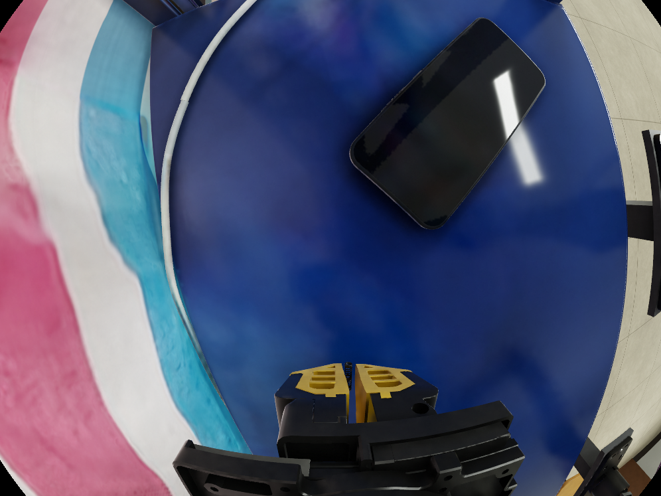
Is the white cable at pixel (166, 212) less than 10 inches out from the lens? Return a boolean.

true

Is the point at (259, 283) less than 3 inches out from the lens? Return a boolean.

false

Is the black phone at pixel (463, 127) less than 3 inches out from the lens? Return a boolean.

false

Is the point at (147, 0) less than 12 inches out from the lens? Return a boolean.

true

